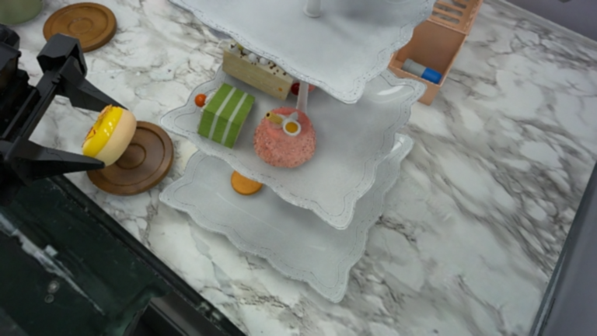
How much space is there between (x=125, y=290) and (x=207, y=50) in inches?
14.93

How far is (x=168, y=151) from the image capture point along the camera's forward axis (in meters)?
0.48

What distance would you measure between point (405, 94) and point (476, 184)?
197 millimetres

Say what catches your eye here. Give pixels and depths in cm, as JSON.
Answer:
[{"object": "green cake slice", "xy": [232, 101], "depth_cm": 33.9}, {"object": "yellow donut", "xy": [111, 138], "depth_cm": 36.3}]

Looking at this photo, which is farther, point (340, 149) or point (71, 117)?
point (71, 117)

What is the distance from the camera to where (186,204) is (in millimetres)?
434

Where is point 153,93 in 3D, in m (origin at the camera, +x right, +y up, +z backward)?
(-0.216, 0.111, -0.539)

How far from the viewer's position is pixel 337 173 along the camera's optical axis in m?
0.33

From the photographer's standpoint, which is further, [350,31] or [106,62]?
[106,62]

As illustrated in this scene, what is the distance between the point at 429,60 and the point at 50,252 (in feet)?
1.88

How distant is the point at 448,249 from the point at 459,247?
0.01 meters

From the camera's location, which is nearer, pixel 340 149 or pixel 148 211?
pixel 340 149

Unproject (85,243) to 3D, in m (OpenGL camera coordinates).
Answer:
(-0.250, -0.088, -0.424)

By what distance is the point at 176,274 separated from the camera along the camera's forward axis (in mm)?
414

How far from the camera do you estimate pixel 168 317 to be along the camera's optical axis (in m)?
0.24

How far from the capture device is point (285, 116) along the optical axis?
0.32m

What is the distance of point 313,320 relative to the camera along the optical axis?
0.40m

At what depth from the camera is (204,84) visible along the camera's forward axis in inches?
14.11
